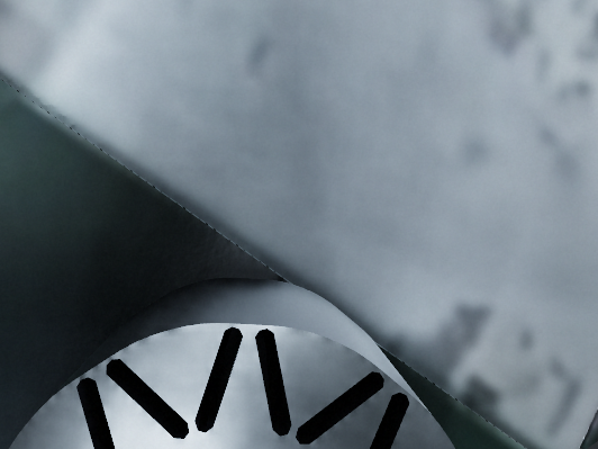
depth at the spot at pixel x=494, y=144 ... 129 mm
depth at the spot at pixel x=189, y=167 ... 124 mm
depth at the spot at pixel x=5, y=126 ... 117 mm
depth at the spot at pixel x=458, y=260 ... 130 mm
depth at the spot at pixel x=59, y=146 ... 118 mm
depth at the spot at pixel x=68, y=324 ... 121 mm
